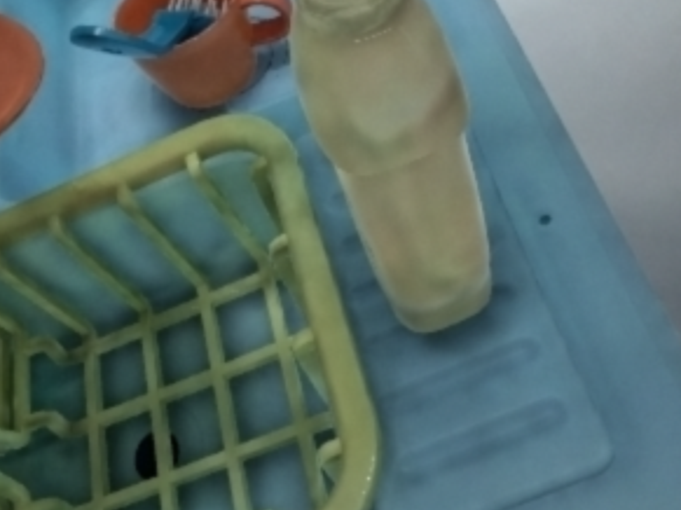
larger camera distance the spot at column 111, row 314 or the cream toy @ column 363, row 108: the spot at column 111, row 314
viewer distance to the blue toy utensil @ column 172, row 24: 307 mm
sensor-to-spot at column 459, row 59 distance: 223 mm
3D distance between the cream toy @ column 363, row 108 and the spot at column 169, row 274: 170 mm
